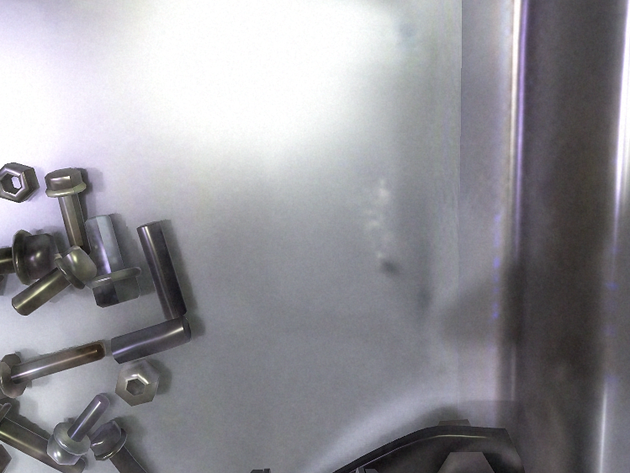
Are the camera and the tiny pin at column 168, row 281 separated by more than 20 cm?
no
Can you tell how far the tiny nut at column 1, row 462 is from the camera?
11.2 cm
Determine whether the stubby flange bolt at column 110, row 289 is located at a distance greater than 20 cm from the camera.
no
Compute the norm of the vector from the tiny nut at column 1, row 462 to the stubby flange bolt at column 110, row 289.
5.0 cm
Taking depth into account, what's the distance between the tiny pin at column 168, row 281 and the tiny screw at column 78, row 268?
1.7 cm
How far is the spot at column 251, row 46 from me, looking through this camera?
9.7 cm
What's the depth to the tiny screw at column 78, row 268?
9.6 cm
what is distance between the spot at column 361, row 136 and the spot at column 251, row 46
2.7 cm
